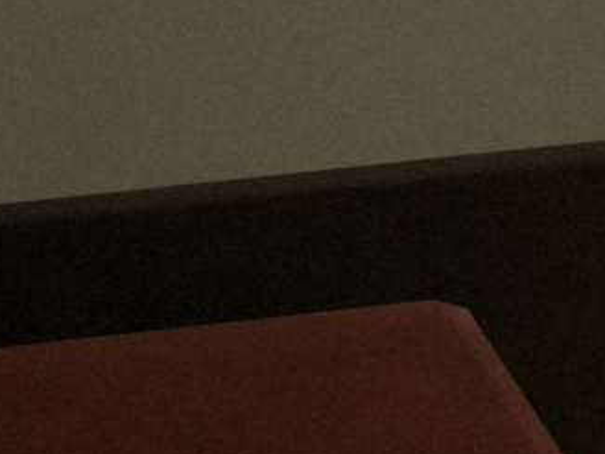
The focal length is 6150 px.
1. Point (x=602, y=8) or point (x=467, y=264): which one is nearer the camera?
point (x=467, y=264)
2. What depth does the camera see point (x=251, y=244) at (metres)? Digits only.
2.61
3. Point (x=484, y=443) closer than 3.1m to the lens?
yes
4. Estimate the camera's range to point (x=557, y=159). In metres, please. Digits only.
2.63
